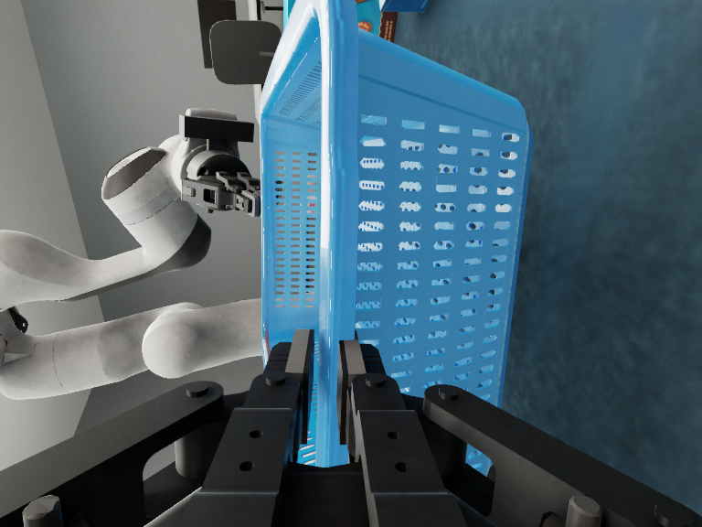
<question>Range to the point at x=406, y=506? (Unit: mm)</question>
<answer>62</answer>
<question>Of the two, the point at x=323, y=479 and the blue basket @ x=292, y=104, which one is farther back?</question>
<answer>blue basket @ x=292, y=104</answer>
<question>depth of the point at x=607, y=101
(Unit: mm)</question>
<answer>254</answer>
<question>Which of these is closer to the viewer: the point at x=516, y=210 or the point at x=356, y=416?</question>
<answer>point at x=356, y=416</answer>
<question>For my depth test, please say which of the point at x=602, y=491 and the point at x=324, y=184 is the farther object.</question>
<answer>point at x=324, y=184</answer>
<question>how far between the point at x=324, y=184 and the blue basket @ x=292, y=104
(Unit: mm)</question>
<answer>232</answer>
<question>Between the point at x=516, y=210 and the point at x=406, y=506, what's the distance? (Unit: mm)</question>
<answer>156</answer>
